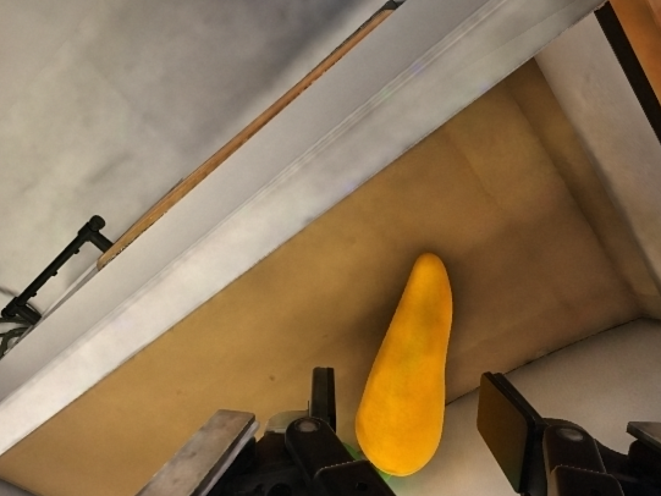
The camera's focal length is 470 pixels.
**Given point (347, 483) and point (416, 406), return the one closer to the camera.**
It looks like point (347, 483) is nearer.

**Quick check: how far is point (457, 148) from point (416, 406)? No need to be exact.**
I get 0.10 m.

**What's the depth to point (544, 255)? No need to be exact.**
Estimated at 0.19 m.

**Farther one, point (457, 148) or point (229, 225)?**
Point (457, 148) is further away.

